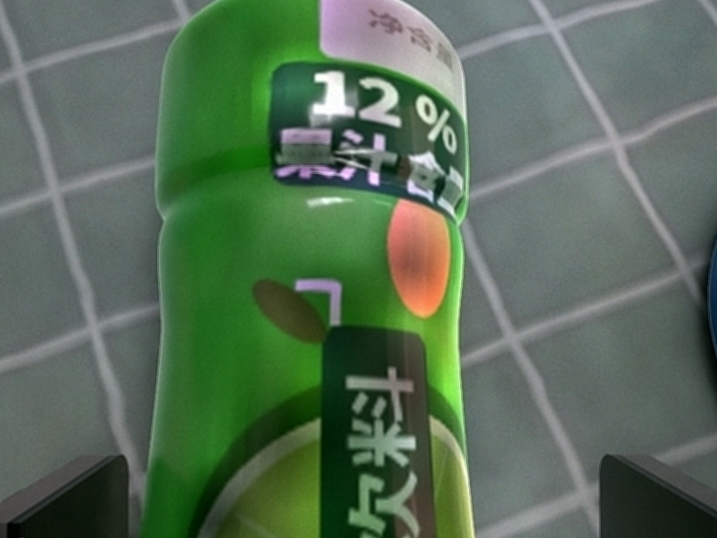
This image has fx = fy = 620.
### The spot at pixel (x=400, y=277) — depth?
4.0in.

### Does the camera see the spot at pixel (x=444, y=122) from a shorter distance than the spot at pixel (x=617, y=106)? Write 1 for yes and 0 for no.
1

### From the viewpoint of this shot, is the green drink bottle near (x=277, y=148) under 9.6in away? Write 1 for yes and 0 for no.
1

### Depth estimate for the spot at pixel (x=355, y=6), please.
4.2in.

